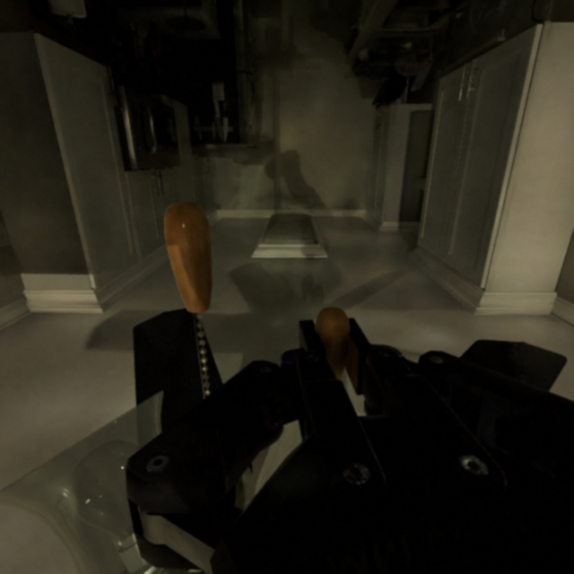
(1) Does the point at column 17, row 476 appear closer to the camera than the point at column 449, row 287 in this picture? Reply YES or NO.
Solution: YES
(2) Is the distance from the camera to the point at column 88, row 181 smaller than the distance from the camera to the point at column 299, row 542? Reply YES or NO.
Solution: NO
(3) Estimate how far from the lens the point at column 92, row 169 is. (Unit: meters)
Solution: 1.50 meters
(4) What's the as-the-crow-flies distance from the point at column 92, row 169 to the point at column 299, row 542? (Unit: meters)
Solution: 1.78 meters
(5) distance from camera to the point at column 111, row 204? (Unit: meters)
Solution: 1.65 meters
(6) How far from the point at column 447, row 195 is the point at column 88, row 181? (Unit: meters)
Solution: 1.80 meters
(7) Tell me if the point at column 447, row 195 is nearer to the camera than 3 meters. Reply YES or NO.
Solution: YES
